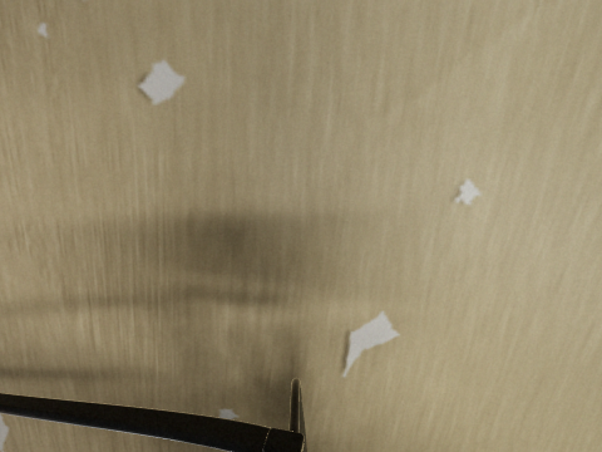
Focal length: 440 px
The depth of pixel (x=262, y=304) is 16 centimetres.
Between pixel (x=262, y=304) and pixel (x=272, y=152), the distance is 6 centimetres.
Pixel (x=554, y=220) lies at a distance from pixel (x=588, y=126) of about 3 centimetres.
From the look of it, pixel (x=320, y=275) is 15 centimetres from the camera.
